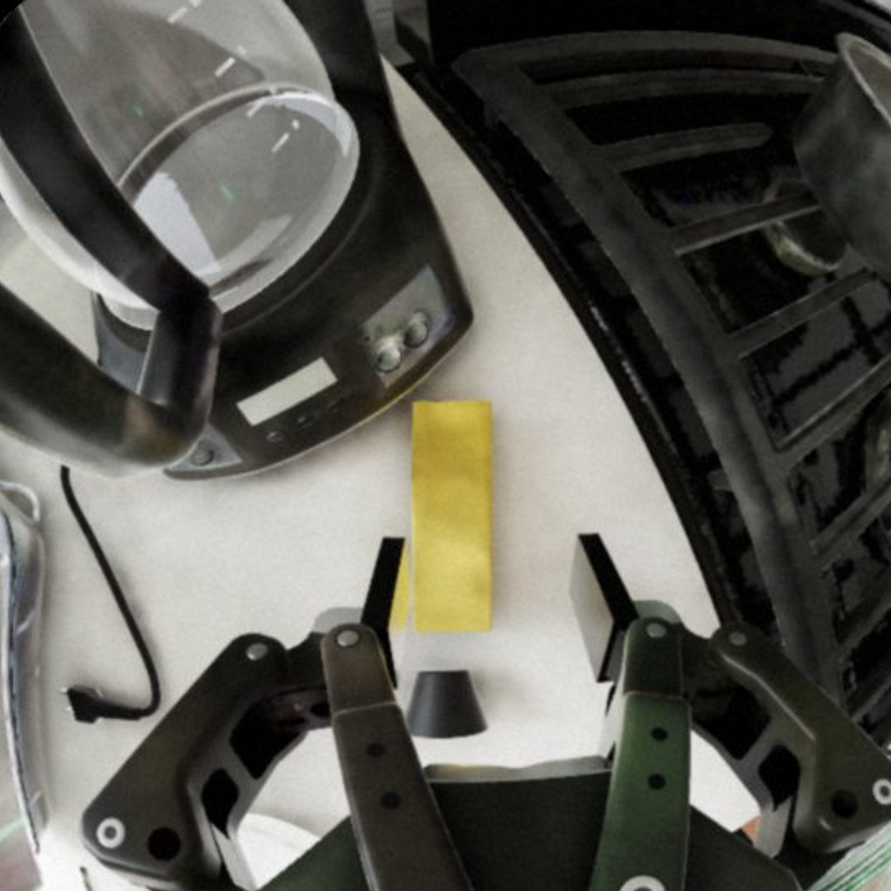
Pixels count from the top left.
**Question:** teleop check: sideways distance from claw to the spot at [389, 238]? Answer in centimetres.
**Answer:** Left: 3.5 cm.

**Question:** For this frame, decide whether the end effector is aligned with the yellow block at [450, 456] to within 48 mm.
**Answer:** Yes.

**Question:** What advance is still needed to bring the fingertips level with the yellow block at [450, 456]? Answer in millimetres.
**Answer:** 34 mm.

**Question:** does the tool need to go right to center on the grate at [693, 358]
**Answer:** Yes.

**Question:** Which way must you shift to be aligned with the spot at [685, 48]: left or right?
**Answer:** Right.

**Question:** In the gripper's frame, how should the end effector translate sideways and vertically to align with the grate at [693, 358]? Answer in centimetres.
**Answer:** Right: 8.0 cm, then up: 5.8 cm.

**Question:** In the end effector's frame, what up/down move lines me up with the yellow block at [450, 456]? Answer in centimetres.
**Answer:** Up: 2.1 cm.

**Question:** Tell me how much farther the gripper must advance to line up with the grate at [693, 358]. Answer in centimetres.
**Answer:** 4.5 cm.

